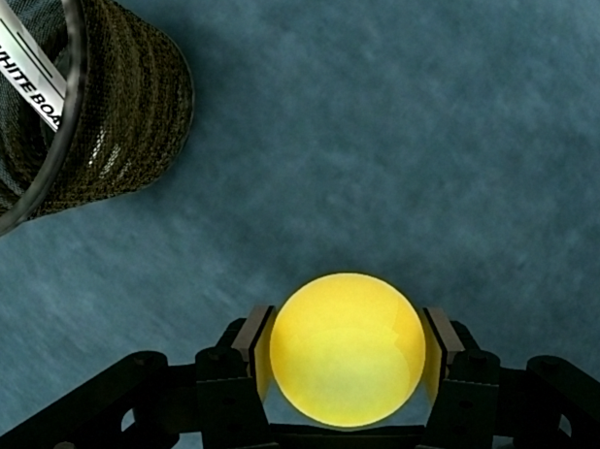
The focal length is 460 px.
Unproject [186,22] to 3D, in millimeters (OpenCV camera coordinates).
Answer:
(-52, -89, 187)

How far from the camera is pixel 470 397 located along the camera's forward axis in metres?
0.08

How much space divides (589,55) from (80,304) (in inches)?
10.82

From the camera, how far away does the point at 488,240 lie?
7.48 inches

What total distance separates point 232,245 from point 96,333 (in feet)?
0.29

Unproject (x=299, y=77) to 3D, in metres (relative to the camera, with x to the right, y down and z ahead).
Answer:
(-0.001, -0.062, 0.186)

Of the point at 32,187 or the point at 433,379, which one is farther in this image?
the point at 433,379

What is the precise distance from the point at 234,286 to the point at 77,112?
12.1cm

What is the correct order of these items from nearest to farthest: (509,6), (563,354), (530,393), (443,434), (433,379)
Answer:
(443,434), (530,393), (433,379), (509,6), (563,354)

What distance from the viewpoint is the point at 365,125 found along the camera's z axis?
0.19 meters

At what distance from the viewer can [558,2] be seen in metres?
0.17

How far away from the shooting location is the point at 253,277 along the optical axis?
0.20 meters

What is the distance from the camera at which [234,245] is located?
7.91 inches

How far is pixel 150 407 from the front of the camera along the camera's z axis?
105 millimetres

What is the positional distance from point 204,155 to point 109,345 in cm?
10.9

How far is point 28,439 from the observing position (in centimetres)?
7.1

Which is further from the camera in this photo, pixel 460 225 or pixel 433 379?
pixel 460 225
